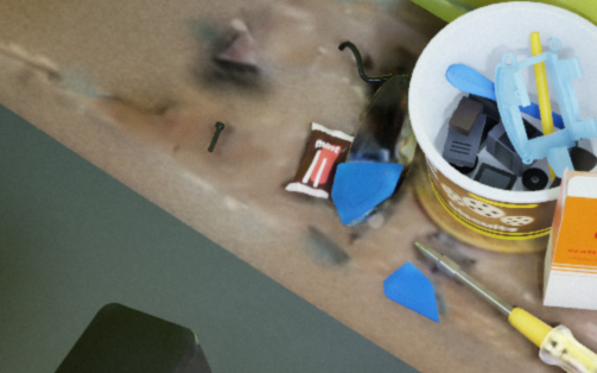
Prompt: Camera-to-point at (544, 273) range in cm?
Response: 108.7

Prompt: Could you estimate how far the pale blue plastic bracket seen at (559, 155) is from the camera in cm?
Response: 107.5

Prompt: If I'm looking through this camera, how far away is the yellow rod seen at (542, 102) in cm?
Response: 109.3

